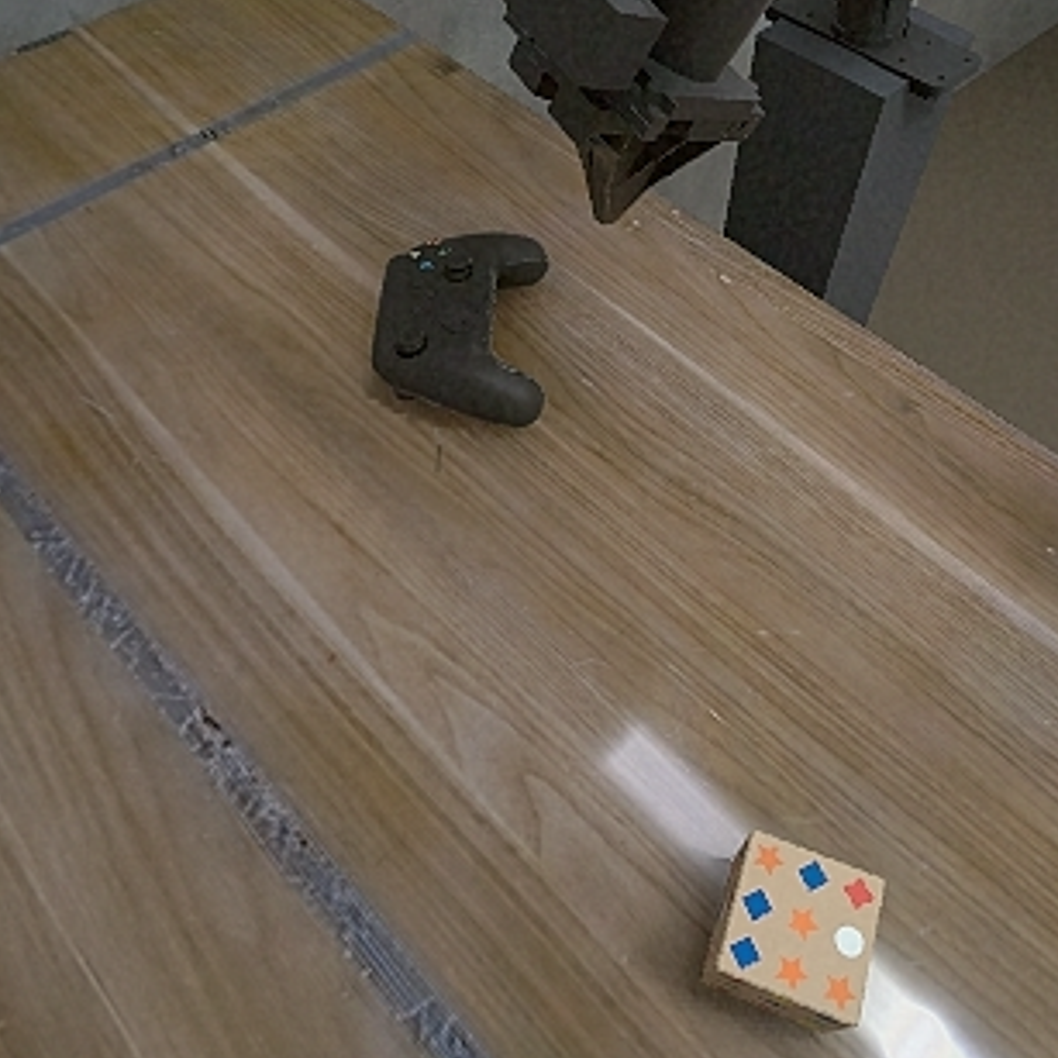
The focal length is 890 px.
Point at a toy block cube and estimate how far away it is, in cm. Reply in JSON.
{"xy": [815, 914], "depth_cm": 35.6}
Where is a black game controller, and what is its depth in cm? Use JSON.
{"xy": [470, 380], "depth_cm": 52.9}
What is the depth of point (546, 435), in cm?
55.6
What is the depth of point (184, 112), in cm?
73.9
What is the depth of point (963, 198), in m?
2.004
